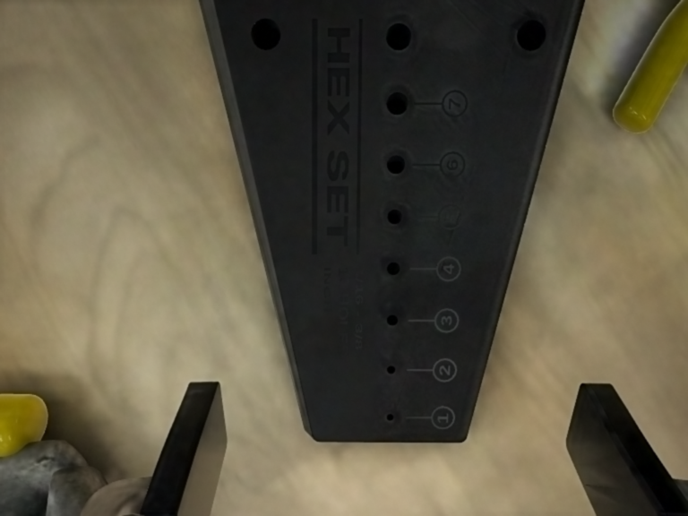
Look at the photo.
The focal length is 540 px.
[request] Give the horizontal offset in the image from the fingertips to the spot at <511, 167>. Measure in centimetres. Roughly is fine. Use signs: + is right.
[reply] +4
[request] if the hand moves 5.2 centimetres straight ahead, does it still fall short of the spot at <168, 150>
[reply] Yes.
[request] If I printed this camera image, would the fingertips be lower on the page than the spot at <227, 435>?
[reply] No.
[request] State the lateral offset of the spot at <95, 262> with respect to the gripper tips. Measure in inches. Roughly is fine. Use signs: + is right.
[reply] -4
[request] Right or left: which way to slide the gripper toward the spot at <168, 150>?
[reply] left
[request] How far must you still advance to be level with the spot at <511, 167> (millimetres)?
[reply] 43
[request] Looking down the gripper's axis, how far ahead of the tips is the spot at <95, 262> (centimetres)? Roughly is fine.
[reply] 6
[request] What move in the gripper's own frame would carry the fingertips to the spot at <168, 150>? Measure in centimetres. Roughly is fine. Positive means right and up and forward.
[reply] [-8, +4, +8]
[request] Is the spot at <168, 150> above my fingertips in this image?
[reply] Yes.
